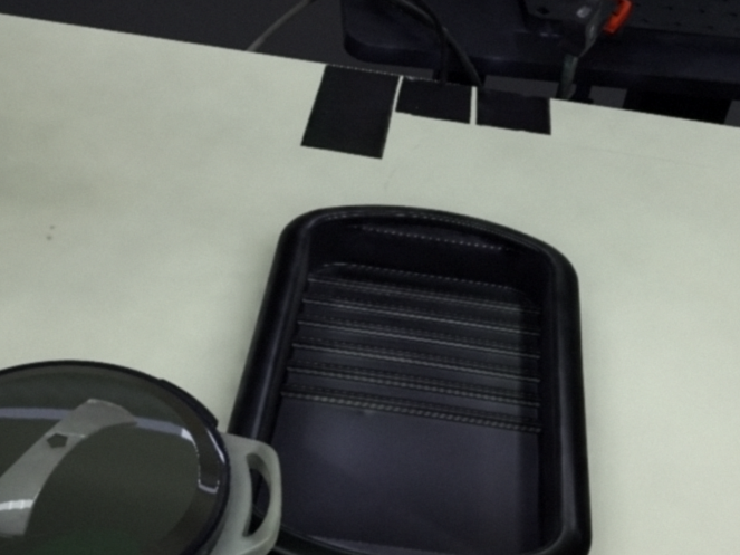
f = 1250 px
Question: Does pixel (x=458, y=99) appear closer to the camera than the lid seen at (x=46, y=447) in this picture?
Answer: no

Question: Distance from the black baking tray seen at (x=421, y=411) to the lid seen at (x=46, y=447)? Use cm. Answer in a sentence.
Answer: The estimated distance from the black baking tray seen at (x=421, y=411) to the lid seen at (x=46, y=447) is 22 centimeters.

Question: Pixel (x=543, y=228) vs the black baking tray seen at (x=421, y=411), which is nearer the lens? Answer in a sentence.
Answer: In this photo, of pixel (x=543, y=228) and the black baking tray seen at (x=421, y=411), the one closer to the camera is the black baking tray seen at (x=421, y=411).

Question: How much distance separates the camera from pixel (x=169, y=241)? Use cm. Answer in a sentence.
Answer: The estimated depth of pixel (x=169, y=241) from the camera is 67 centimeters.

